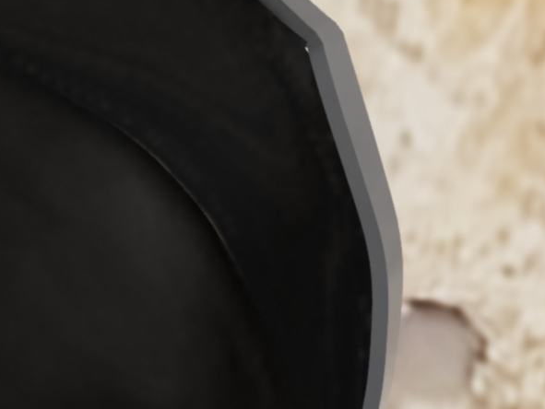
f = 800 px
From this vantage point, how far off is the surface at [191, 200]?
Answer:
About 128 mm.
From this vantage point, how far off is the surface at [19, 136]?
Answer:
About 119 mm.
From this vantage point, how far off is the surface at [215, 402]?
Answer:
About 143 mm.
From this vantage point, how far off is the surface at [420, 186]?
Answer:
About 144 mm.
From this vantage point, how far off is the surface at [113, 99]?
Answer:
About 102 mm.
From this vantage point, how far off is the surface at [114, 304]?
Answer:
About 135 mm.
